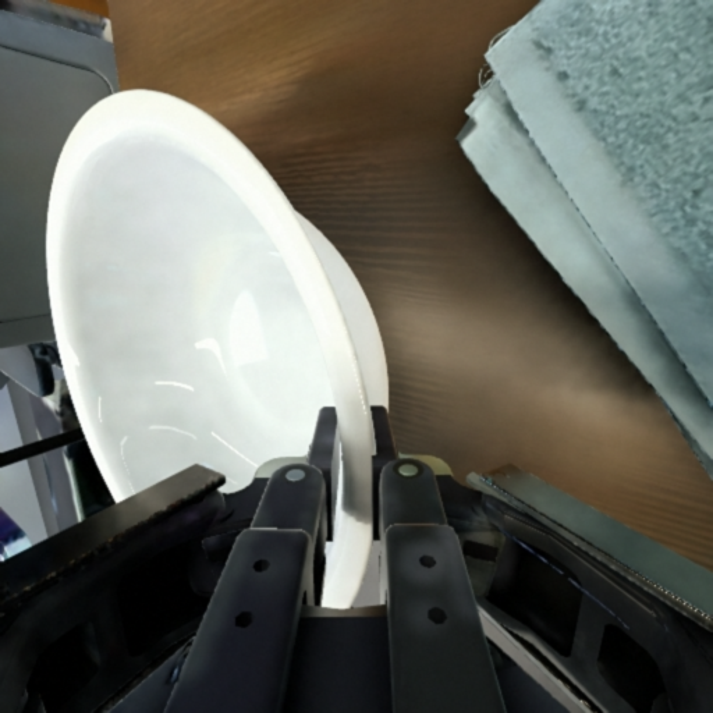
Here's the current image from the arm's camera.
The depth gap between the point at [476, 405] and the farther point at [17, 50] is 413 mm.
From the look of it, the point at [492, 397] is 174 mm from the camera.
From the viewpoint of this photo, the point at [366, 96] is 178 mm away.
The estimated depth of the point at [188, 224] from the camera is 208 mm.
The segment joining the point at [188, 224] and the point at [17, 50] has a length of 648 mm.
